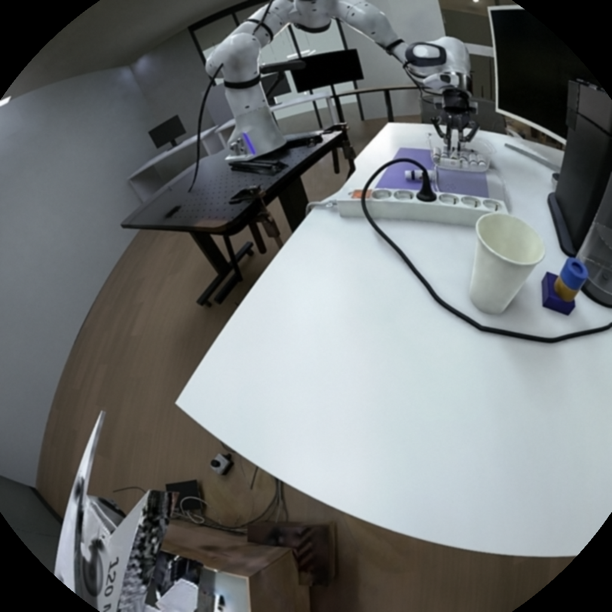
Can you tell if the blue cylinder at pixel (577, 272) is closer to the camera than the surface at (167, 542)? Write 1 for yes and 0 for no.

1

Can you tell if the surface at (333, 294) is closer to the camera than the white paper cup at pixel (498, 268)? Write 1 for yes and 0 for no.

0

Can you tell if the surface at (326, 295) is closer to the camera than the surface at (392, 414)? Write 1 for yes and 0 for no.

0

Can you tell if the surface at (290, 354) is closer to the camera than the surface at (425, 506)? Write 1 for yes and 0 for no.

0

